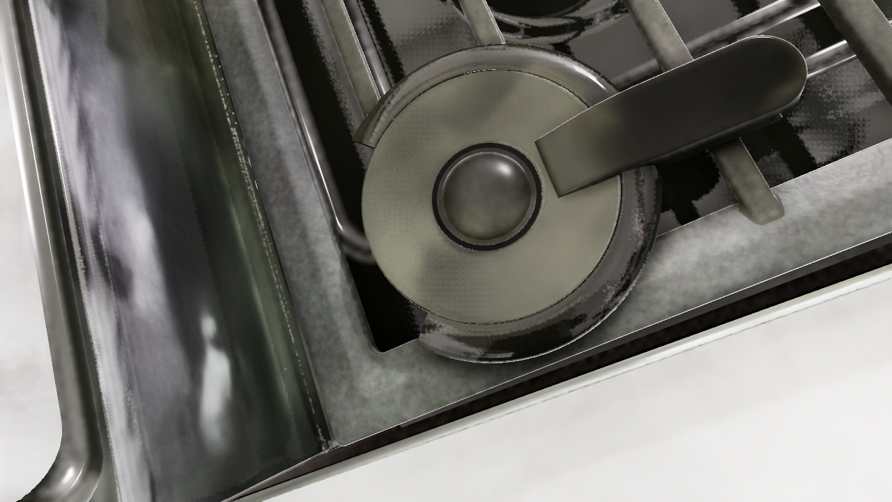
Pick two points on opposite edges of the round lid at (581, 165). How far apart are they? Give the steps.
Real span ≈ 8.7 cm
Edges: (578, 59), (586, 333)
Span in the image = √((586 − 578)² + (333 − 59)²) = 274 px
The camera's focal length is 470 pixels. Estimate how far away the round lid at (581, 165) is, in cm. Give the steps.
Depth = focal length × real span / span in the image = 470 × 8.7 / 274 = 14.9 cm
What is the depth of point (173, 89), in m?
0.202
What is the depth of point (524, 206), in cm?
14.9
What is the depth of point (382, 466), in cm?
18.9
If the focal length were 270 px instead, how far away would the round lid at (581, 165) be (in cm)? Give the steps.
Depth = focal length × real span / span in the image = 270 × 8.7 / 274 = 8.6 cm
